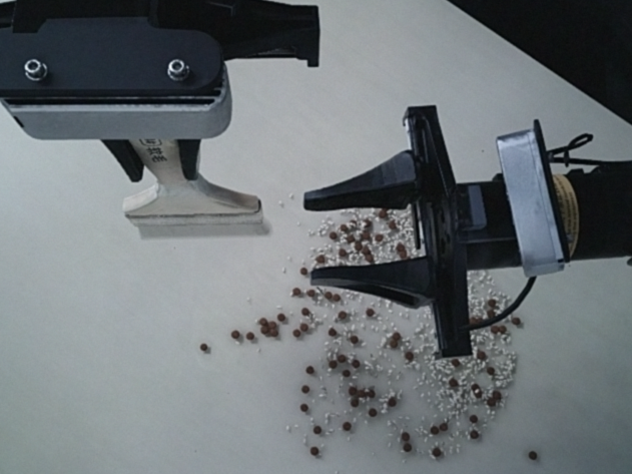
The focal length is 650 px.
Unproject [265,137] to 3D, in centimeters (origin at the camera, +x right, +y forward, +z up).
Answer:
(-4.9, 63.5, 9.6)

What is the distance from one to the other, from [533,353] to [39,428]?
45.9 cm

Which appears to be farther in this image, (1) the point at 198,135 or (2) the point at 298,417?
(2) the point at 298,417

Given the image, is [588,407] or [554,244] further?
[588,407]

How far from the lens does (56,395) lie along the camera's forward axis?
1.929ft

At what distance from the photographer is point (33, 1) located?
217mm

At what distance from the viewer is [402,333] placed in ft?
1.999

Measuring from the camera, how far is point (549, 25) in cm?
71.4

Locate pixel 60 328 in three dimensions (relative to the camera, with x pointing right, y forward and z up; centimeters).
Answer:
(-23.6, 59.8, -8.4)

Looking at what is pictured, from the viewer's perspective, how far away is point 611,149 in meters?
0.647

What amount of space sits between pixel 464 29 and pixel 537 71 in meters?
0.085

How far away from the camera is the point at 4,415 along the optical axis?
1.914 feet

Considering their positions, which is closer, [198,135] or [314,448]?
[198,135]

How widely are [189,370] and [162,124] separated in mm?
414

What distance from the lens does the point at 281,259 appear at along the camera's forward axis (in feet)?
2.022

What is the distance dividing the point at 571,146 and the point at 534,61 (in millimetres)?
258

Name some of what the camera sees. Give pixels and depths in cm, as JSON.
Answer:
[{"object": "paint brush", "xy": [201, 215], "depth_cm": 44.6}]

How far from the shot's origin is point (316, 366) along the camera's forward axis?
60.1 cm
